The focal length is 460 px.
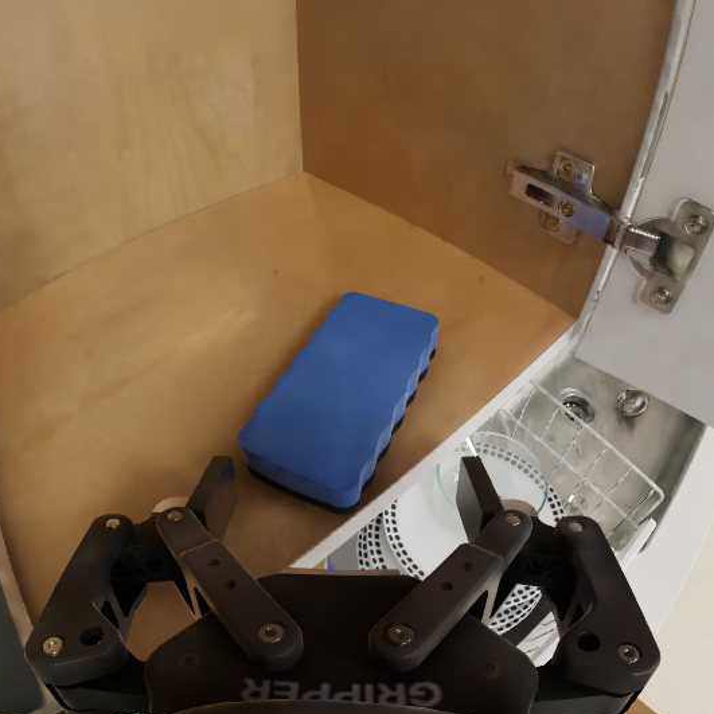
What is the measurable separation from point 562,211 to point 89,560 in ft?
0.836

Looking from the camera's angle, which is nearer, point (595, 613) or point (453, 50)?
point (595, 613)

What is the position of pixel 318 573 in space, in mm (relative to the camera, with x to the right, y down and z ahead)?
(-10, 53, 105)

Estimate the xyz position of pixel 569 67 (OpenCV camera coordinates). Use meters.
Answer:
(0.105, -0.147, 0.183)

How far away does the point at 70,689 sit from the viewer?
0.224 feet

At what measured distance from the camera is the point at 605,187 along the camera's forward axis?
20.4 centimetres

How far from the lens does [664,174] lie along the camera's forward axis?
17.1 centimetres

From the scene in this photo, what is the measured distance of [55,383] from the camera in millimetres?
219

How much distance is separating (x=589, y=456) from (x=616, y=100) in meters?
0.904

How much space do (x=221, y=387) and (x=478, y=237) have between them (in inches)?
7.41

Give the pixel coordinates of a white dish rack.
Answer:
(629, 543)

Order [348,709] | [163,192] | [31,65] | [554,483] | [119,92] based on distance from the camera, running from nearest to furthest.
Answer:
[348,709]
[31,65]
[119,92]
[163,192]
[554,483]

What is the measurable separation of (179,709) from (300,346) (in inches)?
7.44

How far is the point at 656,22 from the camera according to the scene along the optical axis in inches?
5.37

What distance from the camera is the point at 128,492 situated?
176mm

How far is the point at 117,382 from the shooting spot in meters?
0.220

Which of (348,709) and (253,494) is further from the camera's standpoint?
(253,494)

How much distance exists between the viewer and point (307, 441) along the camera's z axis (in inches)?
6.74
